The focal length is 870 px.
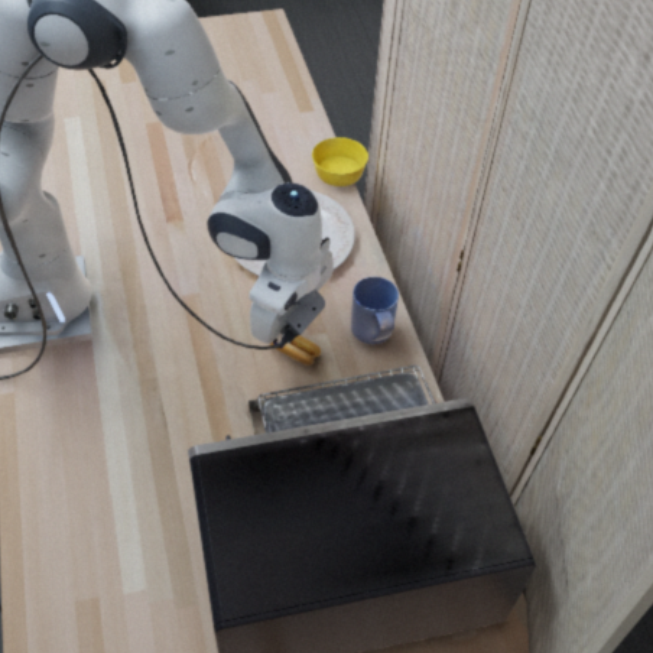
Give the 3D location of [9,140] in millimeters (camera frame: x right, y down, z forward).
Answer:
(-473, -277, 1300)

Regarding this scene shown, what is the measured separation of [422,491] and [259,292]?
428mm

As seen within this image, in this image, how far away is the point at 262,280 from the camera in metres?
1.392

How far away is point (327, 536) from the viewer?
1111mm

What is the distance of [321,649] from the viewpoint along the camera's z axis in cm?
116.9

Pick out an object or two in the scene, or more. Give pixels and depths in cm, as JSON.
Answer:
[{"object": "yellow bowl", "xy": [330, 158], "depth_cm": 192.3}, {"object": "blue mug", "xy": [370, 327], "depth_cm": 155.3}, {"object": "black toaster oven", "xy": [311, 559], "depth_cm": 109.1}]

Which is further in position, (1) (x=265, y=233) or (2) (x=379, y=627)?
(1) (x=265, y=233)

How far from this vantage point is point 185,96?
1161mm

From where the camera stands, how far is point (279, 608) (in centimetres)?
104.9

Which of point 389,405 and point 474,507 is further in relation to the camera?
point 389,405

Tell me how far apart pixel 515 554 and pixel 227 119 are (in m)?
0.710

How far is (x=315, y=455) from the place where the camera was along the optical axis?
118.7cm

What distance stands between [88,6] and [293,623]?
0.795 metres

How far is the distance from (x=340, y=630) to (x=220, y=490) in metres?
0.242

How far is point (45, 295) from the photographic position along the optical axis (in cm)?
151.1

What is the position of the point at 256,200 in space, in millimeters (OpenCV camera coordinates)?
(-106, -191, 1319)

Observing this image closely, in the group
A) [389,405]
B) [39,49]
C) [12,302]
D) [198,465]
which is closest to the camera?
[39,49]

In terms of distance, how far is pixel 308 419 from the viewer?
4.433 ft
